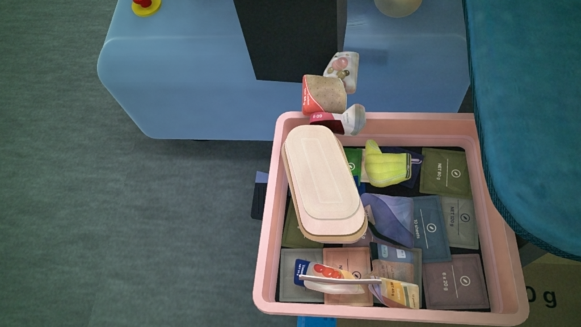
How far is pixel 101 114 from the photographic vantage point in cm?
120.9

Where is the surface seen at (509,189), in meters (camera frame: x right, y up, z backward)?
(0.139, -0.016, -0.278)

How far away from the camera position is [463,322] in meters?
0.473

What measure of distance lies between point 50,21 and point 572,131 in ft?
4.964

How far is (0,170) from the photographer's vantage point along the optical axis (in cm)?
116.6

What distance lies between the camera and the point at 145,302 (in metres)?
0.973

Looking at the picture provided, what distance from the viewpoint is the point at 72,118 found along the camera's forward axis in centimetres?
121.4

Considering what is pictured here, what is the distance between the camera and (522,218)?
0.891ft

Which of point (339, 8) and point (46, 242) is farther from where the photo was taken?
point (46, 242)

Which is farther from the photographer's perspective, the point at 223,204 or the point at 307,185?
the point at 223,204

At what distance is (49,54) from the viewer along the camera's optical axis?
4.357 feet

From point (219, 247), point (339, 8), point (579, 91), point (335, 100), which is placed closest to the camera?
point (579, 91)

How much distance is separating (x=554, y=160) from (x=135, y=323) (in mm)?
914

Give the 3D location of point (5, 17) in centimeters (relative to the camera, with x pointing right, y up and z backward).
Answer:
(-92.3, 47.2, -141.9)

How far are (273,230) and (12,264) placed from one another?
82.7cm

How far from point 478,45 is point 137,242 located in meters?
0.911

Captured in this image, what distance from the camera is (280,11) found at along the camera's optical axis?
59.5 centimetres
